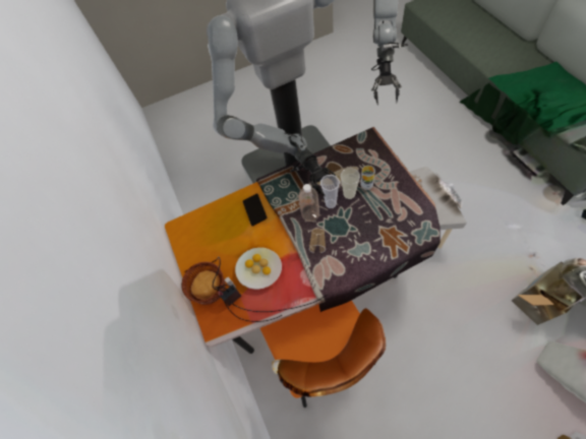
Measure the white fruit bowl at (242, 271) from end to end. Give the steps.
Real size ≈ 20.0 cm
Opposite edges: (235, 268), (281, 268)
Size in the image = 281 - 235 = 46 px
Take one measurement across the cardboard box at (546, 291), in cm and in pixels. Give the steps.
Real size ≈ 23.7 cm
Opposite edges: (535, 279), (565, 312)
Size in the image = √((565 - 535)² + (312 - 279)²) = 45 px
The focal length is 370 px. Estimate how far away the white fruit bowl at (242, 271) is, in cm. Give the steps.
Depth = focal length · real size / size in the image = 370 · 20.0 / 46 = 160.9 cm
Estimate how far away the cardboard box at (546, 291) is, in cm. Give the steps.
Depth = focal length · real size / size in the image = 370 · 23.7 / 45 = 194.9 cm
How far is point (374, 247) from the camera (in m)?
1.623
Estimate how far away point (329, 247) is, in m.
1.639
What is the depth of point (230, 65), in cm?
143.7
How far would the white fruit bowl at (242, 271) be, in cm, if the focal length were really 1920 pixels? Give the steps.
Depth = focal length · real size / size in the image = 1920 · 20.0 / 46 = 834.8 cm
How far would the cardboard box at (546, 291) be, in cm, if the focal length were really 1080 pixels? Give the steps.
Depth = focal length · real size / size in the image = 1080 · 23.7 / 45 = 568.8 cm
